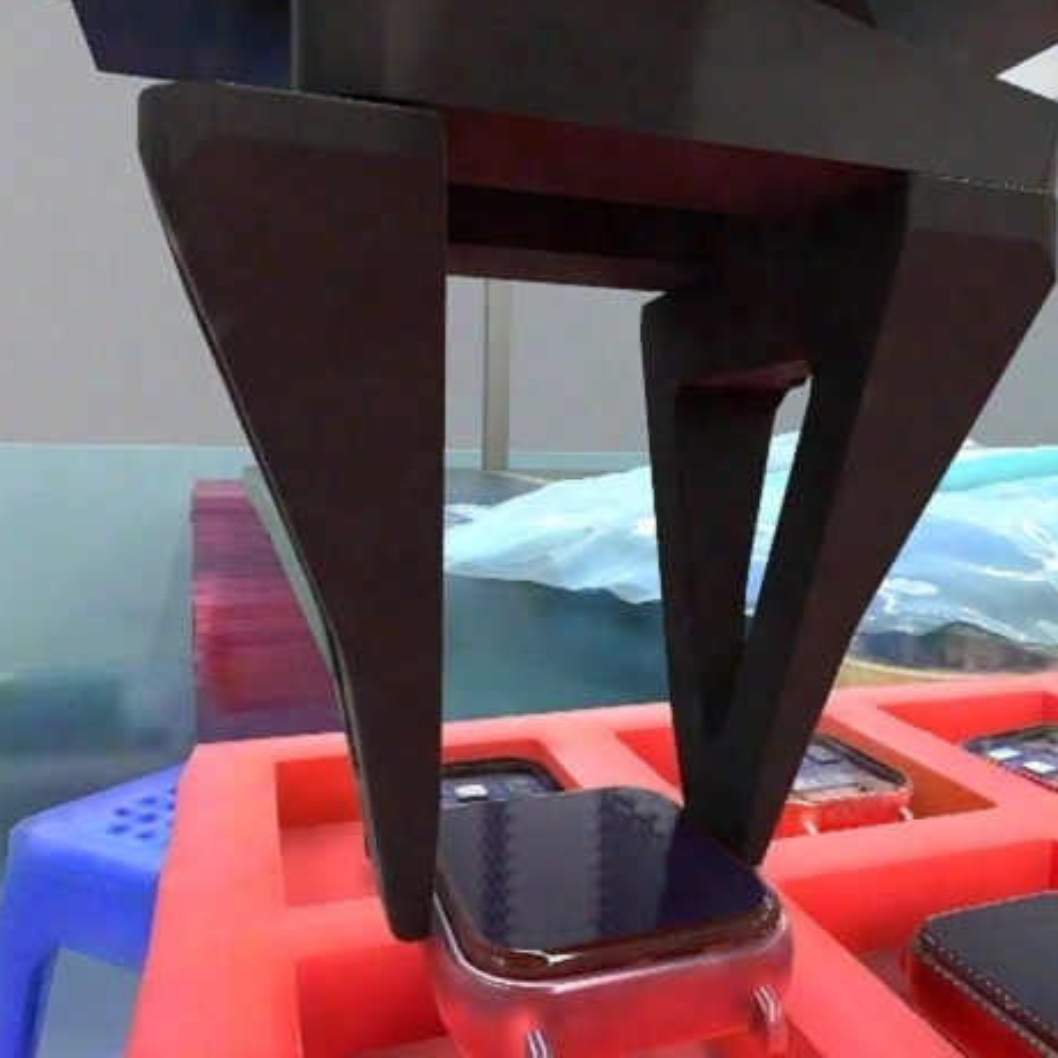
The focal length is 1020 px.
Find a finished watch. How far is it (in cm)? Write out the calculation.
Position in the image: (648, 891)
Edges: (431, 921), (791, 921)
Size in pixels = 791 - 431 = 360 px
Actual size: about 3.6 cm
Distance = focal length * actual size / size in pixels = 1020 * 3.6 / 360 = 10.2 cm
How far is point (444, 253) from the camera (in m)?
0.076
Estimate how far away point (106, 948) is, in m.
0.840
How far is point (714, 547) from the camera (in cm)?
13.5
